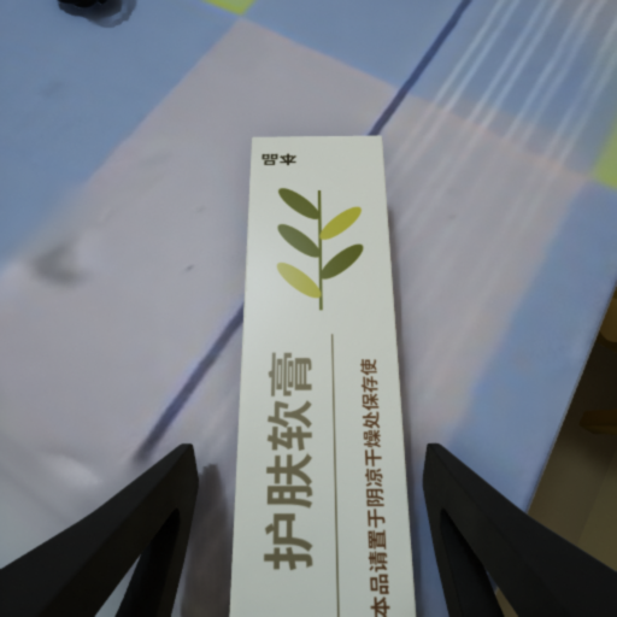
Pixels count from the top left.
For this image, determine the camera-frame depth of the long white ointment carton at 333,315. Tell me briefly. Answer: 100 mm or so.
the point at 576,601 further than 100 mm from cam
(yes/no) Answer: No.
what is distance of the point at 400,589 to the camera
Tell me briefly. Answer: The point at 400,589 sits about 83 mm away.
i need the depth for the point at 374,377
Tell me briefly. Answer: It's about 96 mm away.
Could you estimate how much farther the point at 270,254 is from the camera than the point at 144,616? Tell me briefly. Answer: It's 24 mm farther away.
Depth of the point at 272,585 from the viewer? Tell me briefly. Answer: About 83 mm from the camera.
